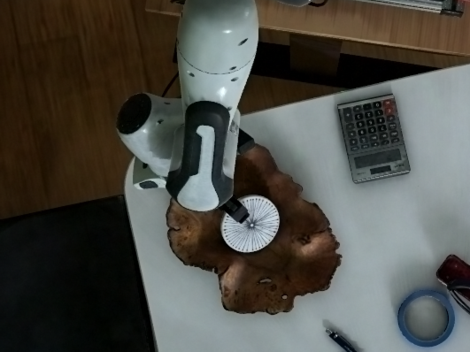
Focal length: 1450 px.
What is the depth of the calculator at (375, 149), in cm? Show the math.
Physical size ≈ 14.6 cm
Opposite edges: (365, 99), (382, 178)
Apparent size = √((382 - 365)² + (178 - 99)²) = 81 px
Distance from the camera = focal length × physical size / apparent size = 1450 × 14.6 / 81 = 261.4 cm
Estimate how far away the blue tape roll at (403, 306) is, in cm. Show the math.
Physical size ≈ 9.8 cm
Opposite edges: (406, 338), (446, 298)
Apparent size = √((446 - 406)² + (338 - 298)²) = 57 px
Distance from the camera = focal length × physical size / apparent size = 1450 × 9.8 / 57 = 249.3 cm
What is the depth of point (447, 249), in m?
2.506
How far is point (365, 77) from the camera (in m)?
3.173
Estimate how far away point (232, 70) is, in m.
1.943
